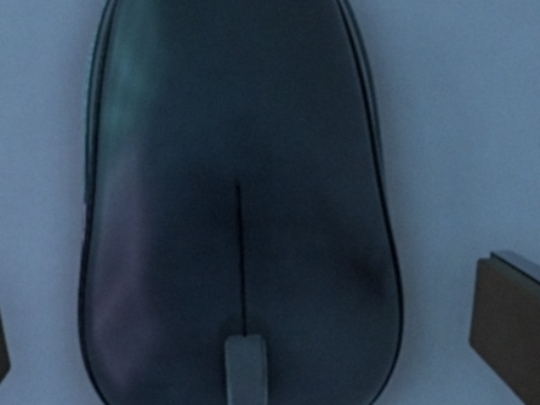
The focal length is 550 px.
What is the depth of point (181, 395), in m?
0.090
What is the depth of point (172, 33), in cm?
7.9
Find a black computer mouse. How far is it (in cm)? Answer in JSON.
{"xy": [189, 210], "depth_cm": 8.0}
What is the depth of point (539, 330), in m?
0.062
